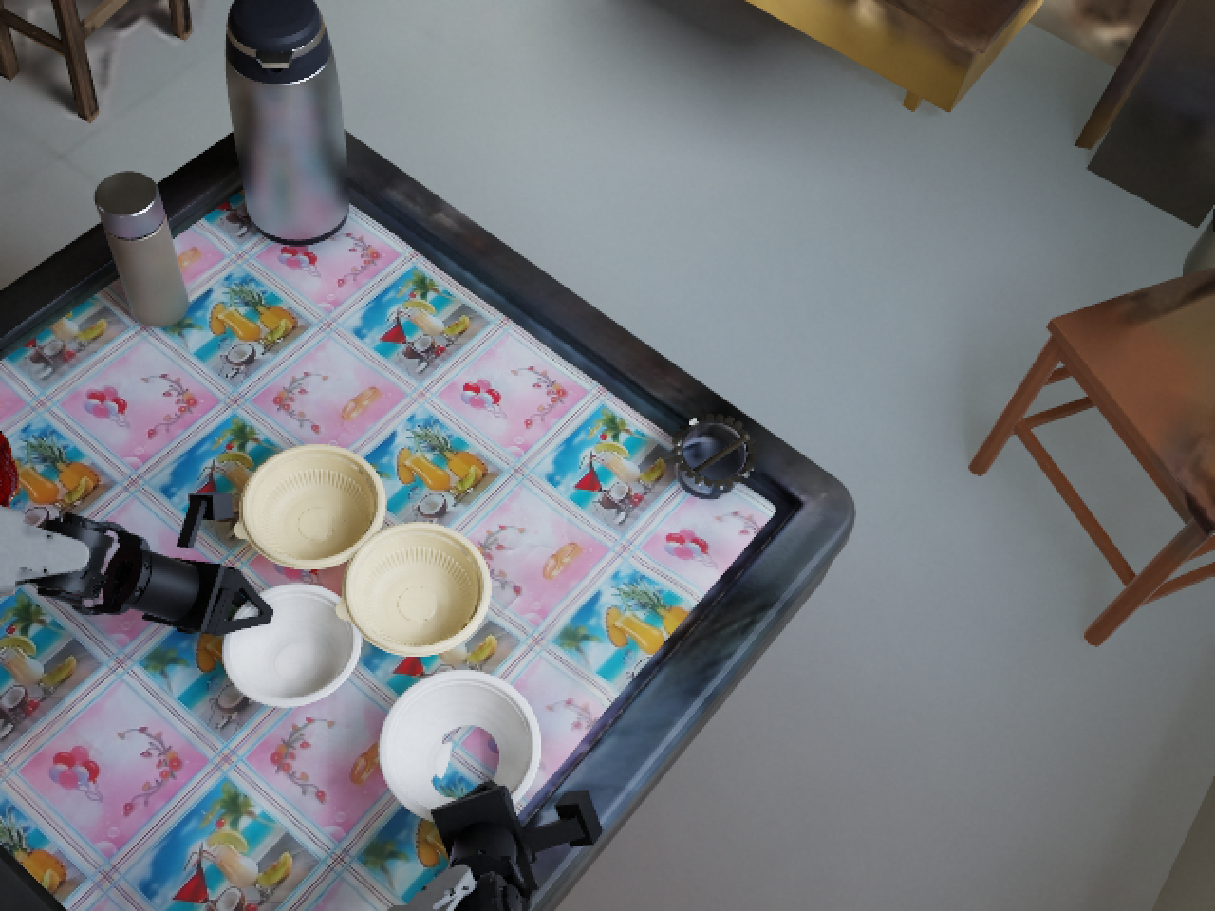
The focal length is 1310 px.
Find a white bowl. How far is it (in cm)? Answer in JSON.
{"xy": [504, 706], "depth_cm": 130.5}
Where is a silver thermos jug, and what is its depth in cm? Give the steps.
Pixel: (293, 141)
Opposite edges: (233, 137), (343, 127)
Size in the image = sqrt((343 - 233)**2 + (137 - 127)**2) = 110 px
True size ~ 12.5 cm
Depth = focal length * true size / size in the image = 1310 * 12.5 / 110 = 148.9 cm
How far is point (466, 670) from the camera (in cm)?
130.1
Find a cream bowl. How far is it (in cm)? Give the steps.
Pixel: (287, 513)
Opposite edges: (243, 489), (381, 523)
Size in the image = sqrt((381 - 243)**2 + (523 - 489)**2) = 142 px
True size ~ 15.2 cm
Depth = focal length * true size / size in the image = 1310 * 15.2 / 142 = 140.2 cm
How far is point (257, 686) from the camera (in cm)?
130.6
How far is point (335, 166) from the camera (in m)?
1.550
